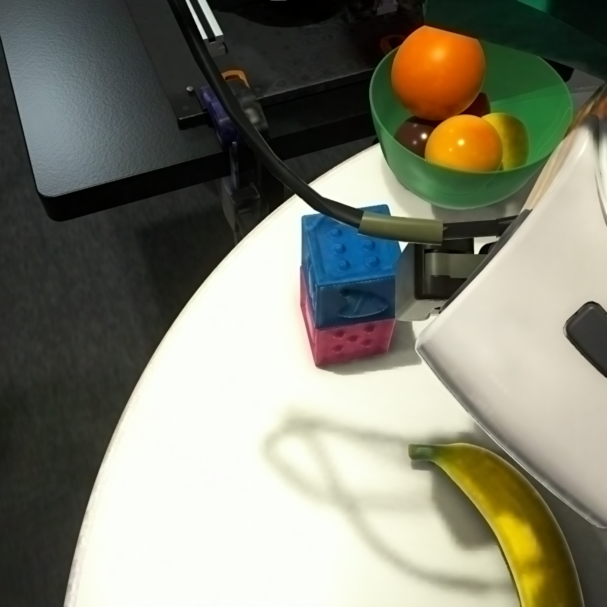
Which is at less depth: the banana near (537,564) or the orange fruit near (439,61)?

the banana

Next: depth of point (56,373) minus depth of point (195,78).

That's about 942 mm.

Estimate, in the real 3D scene, the distance from the orange fruit near (439,61) to the banana near (537,564).

They're about 343 mm apart.

Quick one: point (259,175) or point (225,502), which is farther out from the camera?

Point (259,175) is further.

Distance of point (293,232) from the lens?

It's roughly 583 mm from the lens.

